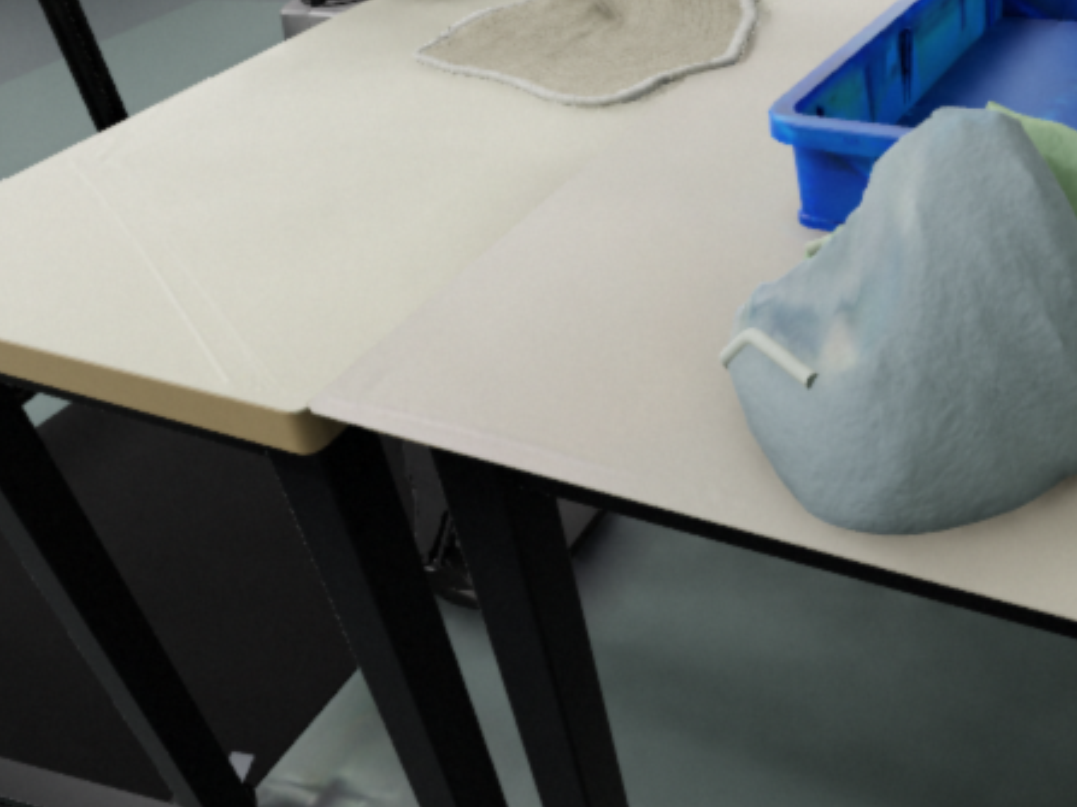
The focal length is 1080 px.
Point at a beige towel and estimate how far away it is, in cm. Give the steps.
Position in the image: (658, 3)
Endpoints: (445, 31), (758, 24)
Size in the image = √((758 - 445)² + (31 - 24)²) = 313 px
Real size ≈ 25.7 cm
Depth = focal length × real size / size in the image = 1080 × 25.7 / 313 = 88.7 cm
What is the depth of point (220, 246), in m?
0.623
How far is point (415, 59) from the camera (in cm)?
85.4
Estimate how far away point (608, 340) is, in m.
0.497
